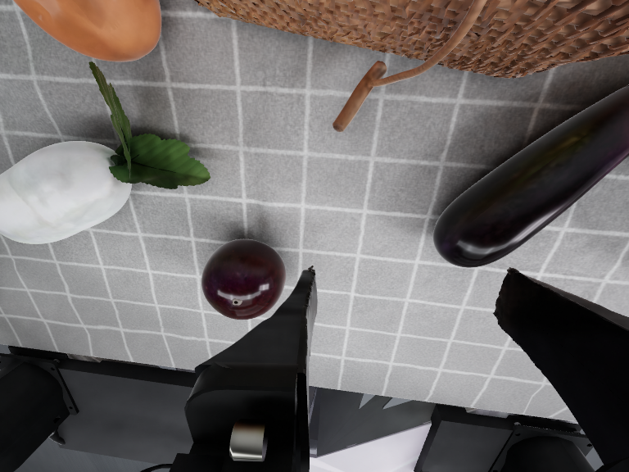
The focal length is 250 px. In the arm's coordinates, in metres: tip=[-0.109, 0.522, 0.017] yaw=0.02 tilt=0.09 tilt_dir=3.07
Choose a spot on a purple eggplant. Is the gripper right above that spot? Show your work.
Purple eggplant: pixel (539, 196)
Spot straight below the gripper: (382, 225)
Error right in the picture ~ 0.074 m
Error up in the picture ~ 0.037 m
Picture right, in the arm's axes = (cos(yaw), sin(yaw)) = (cos(0.02), sin(0.02)) = (1.000, 0.020)
Picture up, in the arm's axes = (-sin(yaw), cos(yaw)) = (-0.020, 1.000)
Move = error right * picture right + error up * picture up = 0.074 * (1.000, 0.020) + 0.037 * (-0.020, 1.000) = (0.073, 0.038) m
New position = tip + move = (-0.109, 0.522) + (0.073, 0.038) = (-0.036, 0.560) m
Distance to move = sqrt(0.073**2 + 0.038**2) = 0.082 m
Lined up (within 0.02 m)? 0.082 >= 0.02, so no
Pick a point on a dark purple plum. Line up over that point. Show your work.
Dark purple plum: pixel (251, 268)
Spot straight below the gripper: (382, 225)
Error right in the picture ~ -0.091 m
Error up in the picture ~ -0.019 m
Picture right, in the arm's axes = (cos(yaw), sin(yaw)) = (cos(0.02), sin(0.02)) = (1.000, 0.020)
Picture up, in the arm's axes = (-sin(yaw), cos(yaw)) = (-0.020, 1.000)
Move = error right * picture right + error up * picture up = -0.091 * (1.000, 0.020) + (-0.019) * (-0.020, 1.000) = (-0.091, -0.021) m
New position = tip + move = (-0.109, 0.522) + (-0.091, -0.021) = (-0.200, 0.501) m
Distance to move = sqrt((-0.091)**2 + (-0.021)**2) = 0.093 m
Lined up before the move (within 0.02 m)? 0.093 >= 0.02, so no
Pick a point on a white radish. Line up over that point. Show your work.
White radish: pixel (58, 185)
Spot straight below the gripper: (382, 225)
Error right in the picture ~ -0.212 m
Error up in the picture ~ 0.034 m
Picture right, in the arm's axes = (cos(yaw), sin(yaw)) = (cos(0.02), sin(0.02)) = (1.000, 0.020)
Picture up, in the arm's axes = (-sin(yaw), cos(yaw)) = (-0.020, 1.000)
Move = error right * picture right + error up * picture up = -0.212 * (1.000, 0.020) + 0.034 * (-0.020, 1.000) = (-0.213, 0.030) m
New position = tip + move = (-0.109, 0.522) + (-0.213, 0.030) = (-0.322, 0.552) m
Distance to move = sqrt((-0.213)**2 + 0.030**2) = 0.215 m
Lined up before the move (within 0.02 m)? 0.215 >= 0.02, so no
